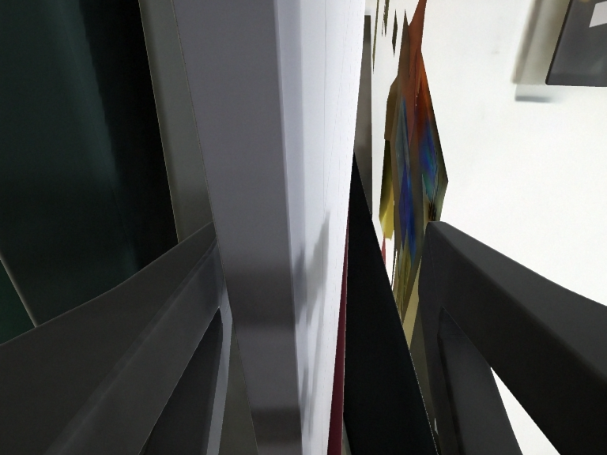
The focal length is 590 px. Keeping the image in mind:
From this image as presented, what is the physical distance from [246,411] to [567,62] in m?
0.936

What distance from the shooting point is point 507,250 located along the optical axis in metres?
1.289

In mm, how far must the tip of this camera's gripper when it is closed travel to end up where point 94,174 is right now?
53

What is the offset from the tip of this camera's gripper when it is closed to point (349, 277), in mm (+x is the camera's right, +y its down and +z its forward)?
(30, 32, 337)

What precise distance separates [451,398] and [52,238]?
9.4 cm

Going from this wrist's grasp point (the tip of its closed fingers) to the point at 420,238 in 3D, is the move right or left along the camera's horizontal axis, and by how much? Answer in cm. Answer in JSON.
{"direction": "right", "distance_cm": 10.3}

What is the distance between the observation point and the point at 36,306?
150 millimetres

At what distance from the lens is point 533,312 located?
0.055 m

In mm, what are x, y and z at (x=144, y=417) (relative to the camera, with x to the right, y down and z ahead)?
(-13, 16, 50)

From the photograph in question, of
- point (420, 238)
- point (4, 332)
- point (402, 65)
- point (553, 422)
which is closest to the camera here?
point (553, 422)

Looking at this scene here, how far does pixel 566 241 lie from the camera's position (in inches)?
49.44

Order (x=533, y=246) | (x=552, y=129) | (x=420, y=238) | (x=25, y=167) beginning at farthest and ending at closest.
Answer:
1. (x=533, y=246)
2. (x=552, y=129)
3. (x=420, y=238)
4. (x=25, y=167)

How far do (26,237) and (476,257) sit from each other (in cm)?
10.3

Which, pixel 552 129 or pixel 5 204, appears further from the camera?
pixel 552 129

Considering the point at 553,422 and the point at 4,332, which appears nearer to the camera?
the point at 553,422

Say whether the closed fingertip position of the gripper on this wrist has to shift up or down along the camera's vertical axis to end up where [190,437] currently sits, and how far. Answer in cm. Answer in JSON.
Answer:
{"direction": "down", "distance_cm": 2.3}

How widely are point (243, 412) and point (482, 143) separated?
1.026 m

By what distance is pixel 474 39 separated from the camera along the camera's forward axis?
964mm

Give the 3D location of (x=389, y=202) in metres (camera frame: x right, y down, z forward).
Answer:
(0.165, -0.048, 1.144)

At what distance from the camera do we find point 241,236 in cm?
6.2

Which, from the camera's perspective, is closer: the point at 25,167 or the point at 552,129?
the point at 25,167

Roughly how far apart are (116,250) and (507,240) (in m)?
1.230

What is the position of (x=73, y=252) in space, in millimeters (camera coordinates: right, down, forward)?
(-52, 6, 135)

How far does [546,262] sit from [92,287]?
4.270ft

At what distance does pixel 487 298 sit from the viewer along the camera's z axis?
65mm

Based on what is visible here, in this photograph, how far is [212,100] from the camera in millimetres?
50

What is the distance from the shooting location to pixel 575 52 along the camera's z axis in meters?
0.918
